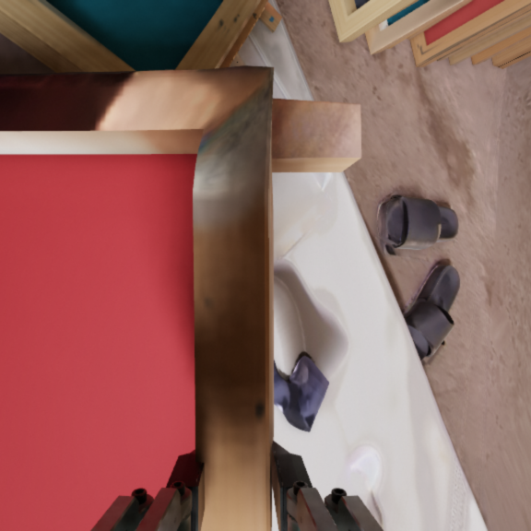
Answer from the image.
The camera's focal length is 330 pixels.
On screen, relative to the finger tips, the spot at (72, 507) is lower.
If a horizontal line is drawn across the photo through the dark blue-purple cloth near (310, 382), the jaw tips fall below it.
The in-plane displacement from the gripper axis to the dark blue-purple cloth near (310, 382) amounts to 11 cm to the right and 5 cm down.
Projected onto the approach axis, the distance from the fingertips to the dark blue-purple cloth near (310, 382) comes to 35 cm.
